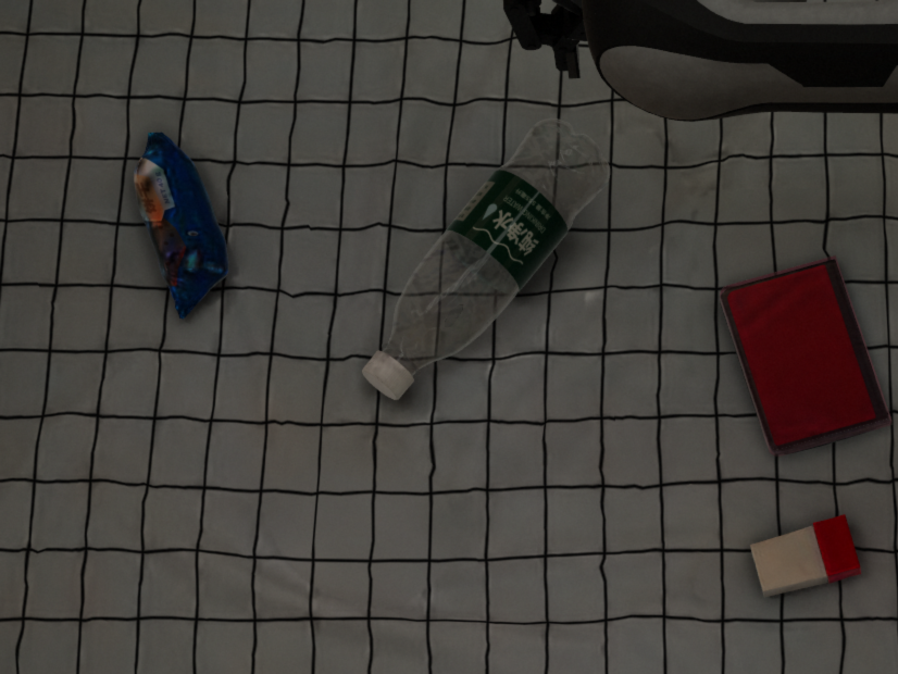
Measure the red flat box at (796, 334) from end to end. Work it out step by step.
Physical span ≈ 12.5 cm
Edge pixels: (775, 272), (832, 442)
Apparent span = √((832 − 775)² + (442 − 272)²) = 179 px
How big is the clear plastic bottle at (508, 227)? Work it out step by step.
Physical span ≈ 19.6 cm
Edge pixels: (398, 361), (586, 135)
Apparent span = √((586 − 398)² + (361 − 135)²) = 294 px
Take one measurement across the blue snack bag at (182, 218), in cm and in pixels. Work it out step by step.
Physical span ≈ 4.6 cm
Edge pixels: (147, 231), (212, 209)
Apparent span = √((212 − 147)² + (231 − 209)²) = 69 px
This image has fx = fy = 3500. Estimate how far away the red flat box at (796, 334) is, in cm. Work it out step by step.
Distance = focal length × physical span / apparent span = 3500 × 12.5 / 179 = 244.4 cm
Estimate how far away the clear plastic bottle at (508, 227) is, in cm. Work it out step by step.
Distance = focal length × physical span / apparent span = 3500 × 19.6 / 294 = 233.3 cm
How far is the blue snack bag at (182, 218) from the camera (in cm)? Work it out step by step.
Distance = focal length × physical span / apparent span = 3500 × 4.6 / 69 = 233.3 cm
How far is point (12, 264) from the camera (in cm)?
236.4
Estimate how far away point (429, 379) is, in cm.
231.8
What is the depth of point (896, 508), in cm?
226.6
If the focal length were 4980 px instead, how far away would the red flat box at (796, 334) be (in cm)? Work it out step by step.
Distance = focal length × physical span / apparent span = 4980 × 12.5 / 179 = 347.8 cm
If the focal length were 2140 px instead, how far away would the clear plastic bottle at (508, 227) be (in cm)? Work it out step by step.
Distance = focal length × physical span / apparent span = 2140 × 19.6 / 294 = 142.7 cm
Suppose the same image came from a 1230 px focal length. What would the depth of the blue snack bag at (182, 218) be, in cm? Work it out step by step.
Distance = focal length × physical span / apparent span = 1230 × 4.6 / 69 = 82.0 cm
